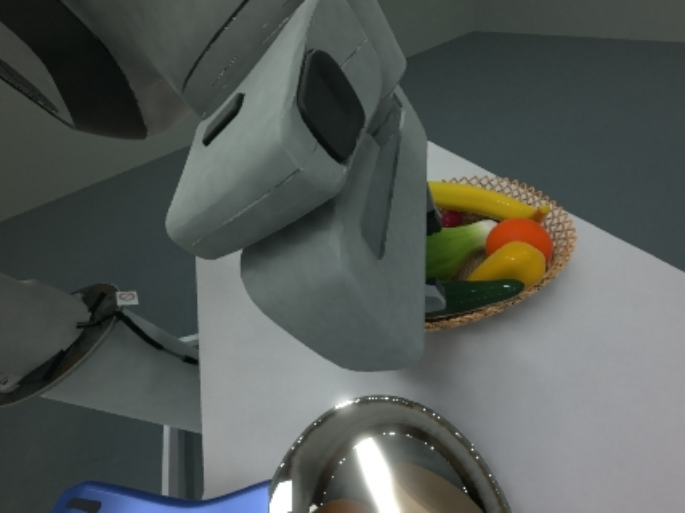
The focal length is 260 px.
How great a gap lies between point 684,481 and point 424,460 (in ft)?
0.66

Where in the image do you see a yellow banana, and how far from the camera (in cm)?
[441,193], 38.2 cm

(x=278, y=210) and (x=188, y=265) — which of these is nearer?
(x=278, y=210)

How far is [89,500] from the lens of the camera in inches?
7.92

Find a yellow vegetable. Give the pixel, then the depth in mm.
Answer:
(530, 273), 247 mm

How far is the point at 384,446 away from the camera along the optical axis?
26.1cm

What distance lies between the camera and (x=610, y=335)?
0.856 ft

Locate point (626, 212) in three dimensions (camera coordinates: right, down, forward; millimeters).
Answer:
(1395, -215, 1163)

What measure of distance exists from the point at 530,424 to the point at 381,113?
0.30m

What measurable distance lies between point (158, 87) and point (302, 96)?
0.11 metres

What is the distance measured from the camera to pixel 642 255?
30.4cm

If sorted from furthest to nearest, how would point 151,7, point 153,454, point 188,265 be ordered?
point 188,265 → point 153,454 → point 151,7

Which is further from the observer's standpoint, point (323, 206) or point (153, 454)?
point (153, 454)

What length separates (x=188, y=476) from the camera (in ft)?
3.31

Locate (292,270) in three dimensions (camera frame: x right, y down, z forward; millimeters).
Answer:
(-14, 4, 83)

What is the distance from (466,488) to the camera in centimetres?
22.2

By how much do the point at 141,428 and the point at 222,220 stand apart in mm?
1547

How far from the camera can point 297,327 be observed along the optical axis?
0.10 m

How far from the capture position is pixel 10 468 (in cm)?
124.9
